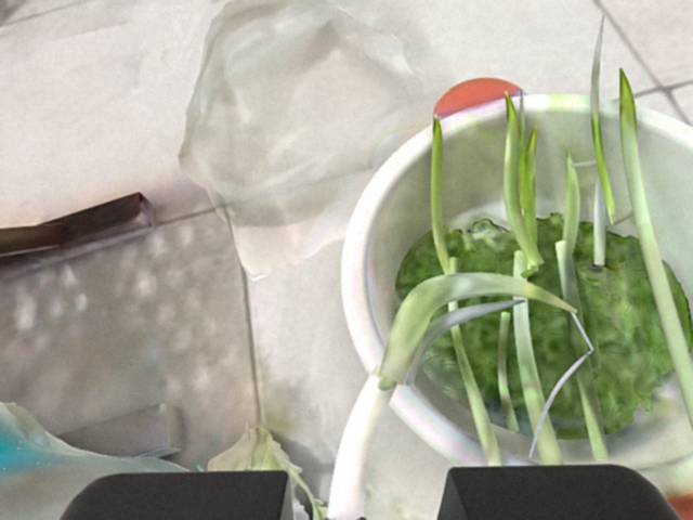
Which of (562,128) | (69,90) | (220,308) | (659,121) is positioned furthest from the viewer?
(69,90)

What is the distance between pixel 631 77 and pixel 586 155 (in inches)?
6.57

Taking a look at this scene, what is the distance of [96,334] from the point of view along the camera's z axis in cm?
42.0

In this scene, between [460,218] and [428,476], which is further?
[460,218]

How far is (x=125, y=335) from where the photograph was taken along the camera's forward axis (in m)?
0.415

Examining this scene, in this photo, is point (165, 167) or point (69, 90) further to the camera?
point (69, 90)

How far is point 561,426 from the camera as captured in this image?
0.945 feet

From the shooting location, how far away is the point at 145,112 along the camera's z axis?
0.538 meters

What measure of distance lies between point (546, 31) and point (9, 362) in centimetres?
60.3

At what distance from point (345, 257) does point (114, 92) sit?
1.404 feet

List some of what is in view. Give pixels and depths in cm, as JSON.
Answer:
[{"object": "folding stool", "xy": [59, 233], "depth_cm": 44.1}, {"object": "long green onion", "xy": [406, 351], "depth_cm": 15.1}]

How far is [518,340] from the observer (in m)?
0.278

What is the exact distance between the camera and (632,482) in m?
0.045

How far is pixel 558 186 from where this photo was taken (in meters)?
0.381

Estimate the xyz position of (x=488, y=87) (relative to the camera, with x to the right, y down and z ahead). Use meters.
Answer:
(0.102, -0.124, 0.343)

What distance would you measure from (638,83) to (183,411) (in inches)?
19.40

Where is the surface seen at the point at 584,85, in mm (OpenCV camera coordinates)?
(225, -166, 452)

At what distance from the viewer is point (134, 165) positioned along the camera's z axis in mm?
504
